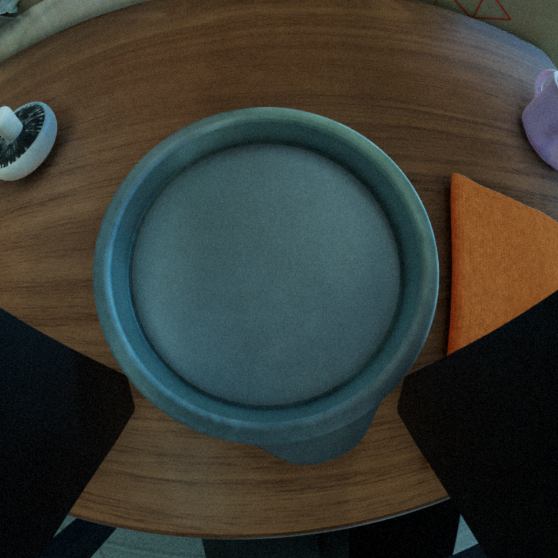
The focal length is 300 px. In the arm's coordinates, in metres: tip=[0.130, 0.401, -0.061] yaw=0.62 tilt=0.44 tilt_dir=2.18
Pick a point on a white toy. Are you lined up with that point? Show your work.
White toy: at (14, 156)
Where the gripper would land: (265, 384)
Gap right in the picture ≈ -0.118 m
Gap up in the picture ≈ 0.091 m
Picture right, in the arm's axes = (cos(yaw), sin(yaw)) = (cos(0.62), sin(0.62)) = (0.814, 0.581)
Picture up, in the arm's axes = (-sin(yaw), cos(yaw)) = (-0.581, 0.814)
Move = gap right × picture right + gap up × picture up = -0.118 × (0.814, 0.581) + 0.091 × (-0.581, 0.814) = (-0.149, 0.006) m
New position = tip + move = (0.130, 0.401) + (-0.149, 0.006) = (-0.019, 0.407) m
Distance to move = √((-0.149)² + 0.006²) = 0.149 m
Lined up (within 0.02 m)? 0.149 ≥ 0.02, so no
